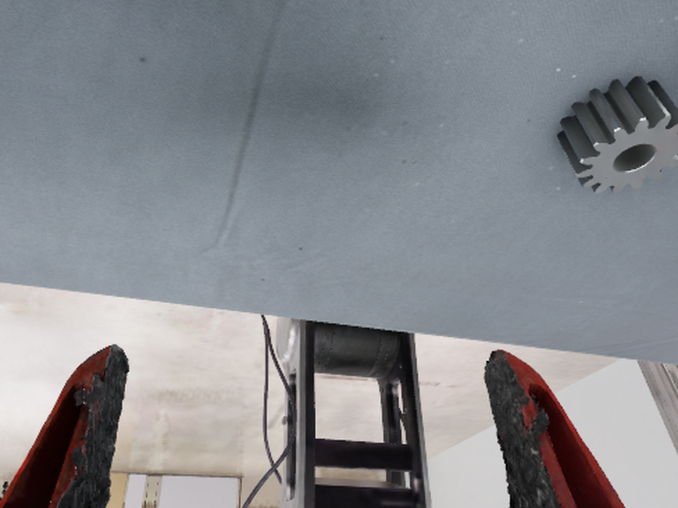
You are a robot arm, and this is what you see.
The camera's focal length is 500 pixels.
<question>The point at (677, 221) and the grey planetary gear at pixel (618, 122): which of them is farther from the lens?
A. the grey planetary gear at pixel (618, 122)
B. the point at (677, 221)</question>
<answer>B.</answer>
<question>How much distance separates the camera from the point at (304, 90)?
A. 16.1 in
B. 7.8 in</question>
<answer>B.</answer>
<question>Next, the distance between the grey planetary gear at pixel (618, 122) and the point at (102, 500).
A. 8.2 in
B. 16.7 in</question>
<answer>A.</answer>
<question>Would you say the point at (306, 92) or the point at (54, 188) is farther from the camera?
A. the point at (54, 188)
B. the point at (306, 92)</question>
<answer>A.</answer>
